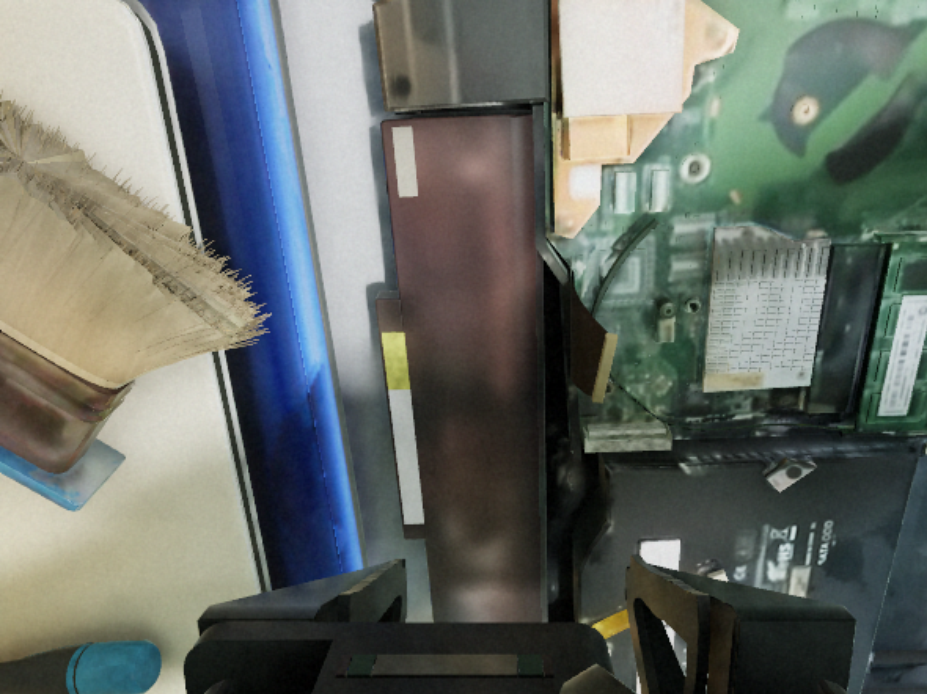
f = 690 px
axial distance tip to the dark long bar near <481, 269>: 3 cm
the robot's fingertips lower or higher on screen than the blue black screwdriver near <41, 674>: higher
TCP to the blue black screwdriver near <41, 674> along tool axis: 2 cm
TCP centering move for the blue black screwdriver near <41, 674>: left by 16 cm, then down by 4 cm
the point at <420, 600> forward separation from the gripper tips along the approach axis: 9 cm
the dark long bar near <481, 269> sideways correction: left by 1 cm
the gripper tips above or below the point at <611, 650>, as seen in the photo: above
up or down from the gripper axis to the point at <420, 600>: down
